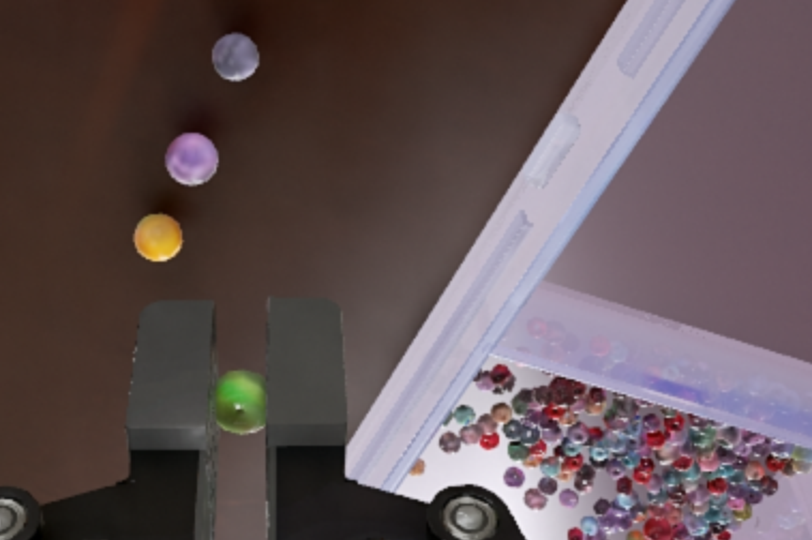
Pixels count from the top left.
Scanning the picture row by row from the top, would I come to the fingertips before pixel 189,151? no
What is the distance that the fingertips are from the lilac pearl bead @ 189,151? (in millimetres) 31 millimetres
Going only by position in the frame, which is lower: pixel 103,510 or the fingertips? pixel 103,510
